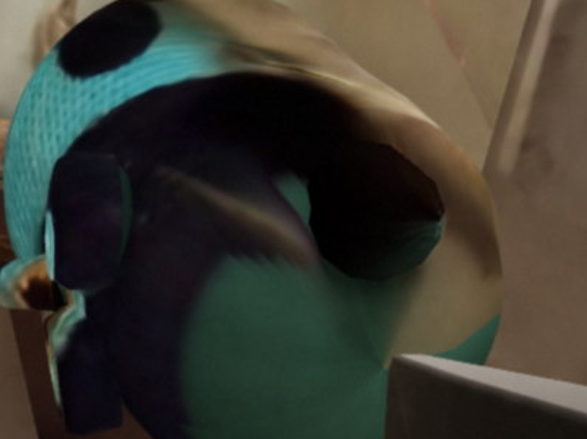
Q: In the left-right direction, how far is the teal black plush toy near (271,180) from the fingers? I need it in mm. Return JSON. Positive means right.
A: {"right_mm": 32}
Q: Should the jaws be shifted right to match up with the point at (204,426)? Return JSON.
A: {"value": true}
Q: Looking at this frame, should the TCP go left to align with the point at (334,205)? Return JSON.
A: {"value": false}
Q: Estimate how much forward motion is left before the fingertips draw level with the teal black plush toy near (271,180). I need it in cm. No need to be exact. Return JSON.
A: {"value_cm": 12}
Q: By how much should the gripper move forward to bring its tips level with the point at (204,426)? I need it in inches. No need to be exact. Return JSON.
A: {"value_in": 4}
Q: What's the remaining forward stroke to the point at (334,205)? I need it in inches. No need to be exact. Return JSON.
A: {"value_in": 4}
